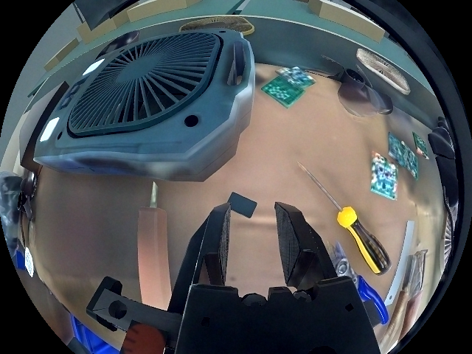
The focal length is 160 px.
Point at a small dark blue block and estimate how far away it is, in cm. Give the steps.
Position in the image: (245, 205)
Edge pixels: (228, 199), (253, 210)
Span in the image = √((253 - 228)² + (210 - 199)²) = 27 px
Real span ≈ 2.0 cm
Distance = focal length × real span / span in the image = 160 × 2.0 / 27 = 11.9 cm
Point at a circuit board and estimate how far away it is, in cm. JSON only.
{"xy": [389, 175], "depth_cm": 12.4}
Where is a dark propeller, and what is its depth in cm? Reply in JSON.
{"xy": [359, 93], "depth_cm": 15.3}
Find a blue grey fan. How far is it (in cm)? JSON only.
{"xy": [133, 123], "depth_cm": 8.8}
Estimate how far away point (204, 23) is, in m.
0.25
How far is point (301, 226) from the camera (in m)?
0.07
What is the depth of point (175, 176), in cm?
10.9
